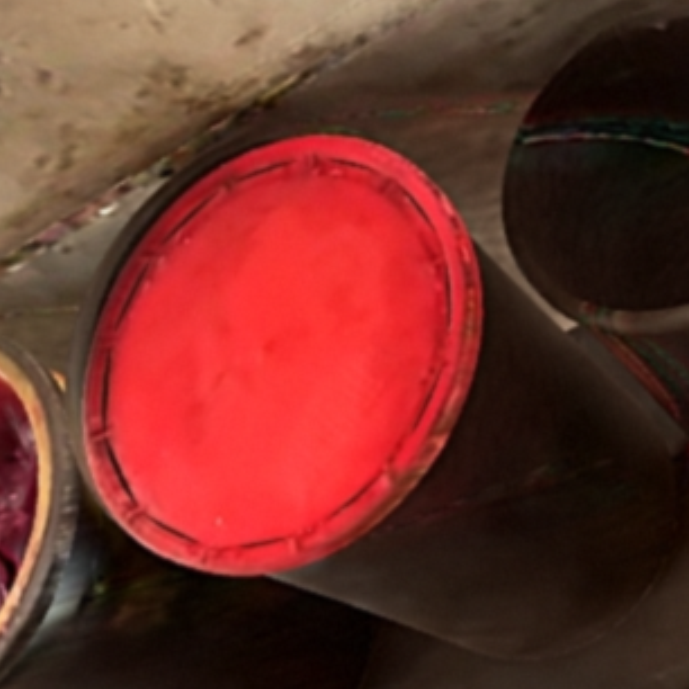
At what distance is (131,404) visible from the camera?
315 millimetres

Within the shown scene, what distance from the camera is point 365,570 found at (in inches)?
12.44

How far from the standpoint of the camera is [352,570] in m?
0.314

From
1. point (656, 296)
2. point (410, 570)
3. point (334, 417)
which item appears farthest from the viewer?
point (656, 296)

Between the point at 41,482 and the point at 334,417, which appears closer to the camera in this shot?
the point at 334,417

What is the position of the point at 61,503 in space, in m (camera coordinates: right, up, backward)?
(-0.069, -0.039, -0.319)

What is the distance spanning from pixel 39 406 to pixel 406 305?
10.7cm

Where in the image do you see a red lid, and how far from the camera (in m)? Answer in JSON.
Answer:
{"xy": [309, 379], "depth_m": 0.289}

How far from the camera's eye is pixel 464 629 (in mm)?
375

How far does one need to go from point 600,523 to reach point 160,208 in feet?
0.485

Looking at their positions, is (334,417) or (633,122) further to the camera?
(633,122)

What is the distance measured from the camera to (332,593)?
1.107 feet

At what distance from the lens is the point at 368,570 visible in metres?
0.316

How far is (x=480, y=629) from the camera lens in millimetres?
376

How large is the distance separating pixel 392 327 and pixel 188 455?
0.188 feet

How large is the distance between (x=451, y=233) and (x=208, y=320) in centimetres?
6.6

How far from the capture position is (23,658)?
320 millimetres

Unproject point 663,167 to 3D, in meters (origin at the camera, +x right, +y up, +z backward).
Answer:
(0.091, 0.051, -0.378)
